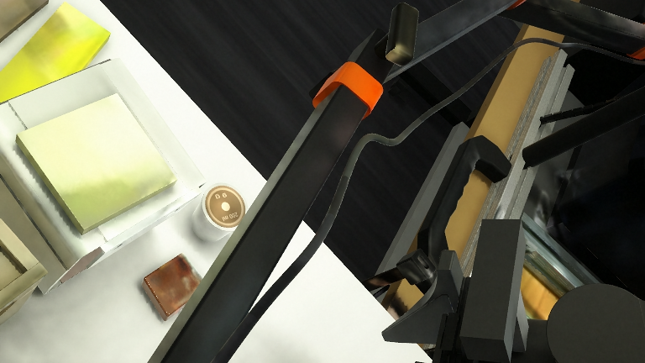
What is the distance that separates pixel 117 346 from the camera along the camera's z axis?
56.1 cm

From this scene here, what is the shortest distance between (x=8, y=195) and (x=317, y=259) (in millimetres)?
324

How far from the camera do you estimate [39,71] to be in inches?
23.47

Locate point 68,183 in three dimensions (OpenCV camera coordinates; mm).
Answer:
(-168, 1, 435)

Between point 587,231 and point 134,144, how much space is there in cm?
63.5

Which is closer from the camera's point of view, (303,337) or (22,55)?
(22,55)

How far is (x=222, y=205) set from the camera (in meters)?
0.608

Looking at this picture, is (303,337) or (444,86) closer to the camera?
(303,337)

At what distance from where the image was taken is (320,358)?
2.154 feet

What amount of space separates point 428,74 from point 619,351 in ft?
5.224

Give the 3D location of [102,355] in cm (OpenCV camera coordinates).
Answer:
(-18.6, 14.6, 55.2)

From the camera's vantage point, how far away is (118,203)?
448 millimetres

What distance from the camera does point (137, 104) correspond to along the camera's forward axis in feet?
1.623

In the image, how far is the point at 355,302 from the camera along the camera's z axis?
701mm

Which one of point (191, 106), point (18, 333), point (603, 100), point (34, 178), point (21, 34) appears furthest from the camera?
point (603, 100)

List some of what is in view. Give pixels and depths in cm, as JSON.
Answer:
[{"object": "small white cup", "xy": [214, 204], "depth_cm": 60.4}, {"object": "wooden shape sorter box", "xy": [13, 291], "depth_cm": 40.5}]

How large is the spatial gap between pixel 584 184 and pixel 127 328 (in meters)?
0.609

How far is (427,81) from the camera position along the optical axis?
187.4 centimetres
